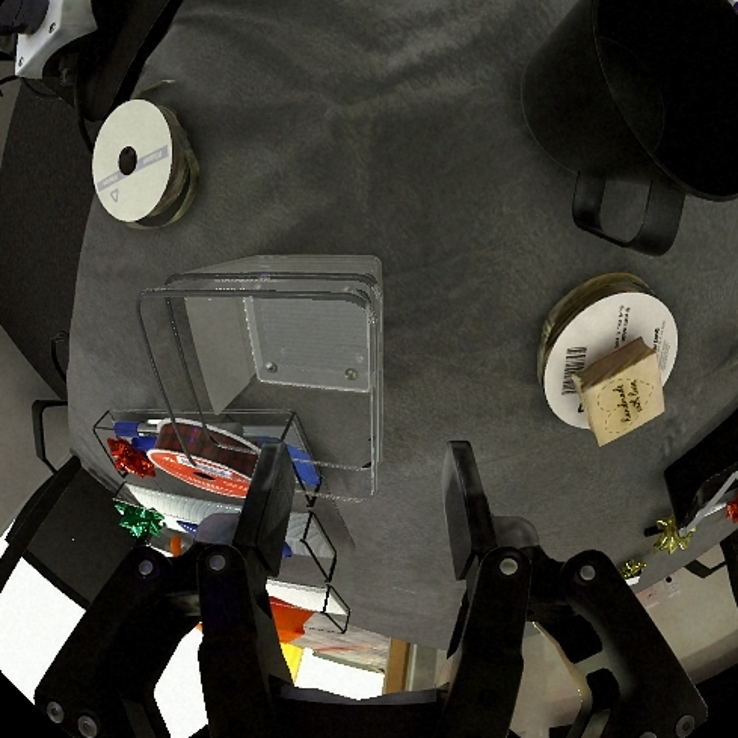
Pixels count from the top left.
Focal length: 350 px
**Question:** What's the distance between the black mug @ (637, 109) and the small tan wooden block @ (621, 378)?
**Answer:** Approximately 140 mm.

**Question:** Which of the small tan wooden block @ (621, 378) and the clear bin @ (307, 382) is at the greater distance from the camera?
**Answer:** The clear bin.

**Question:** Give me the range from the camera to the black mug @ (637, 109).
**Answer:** Approximately 93 mm.

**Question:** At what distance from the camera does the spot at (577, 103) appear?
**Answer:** Approximately 71 mm.

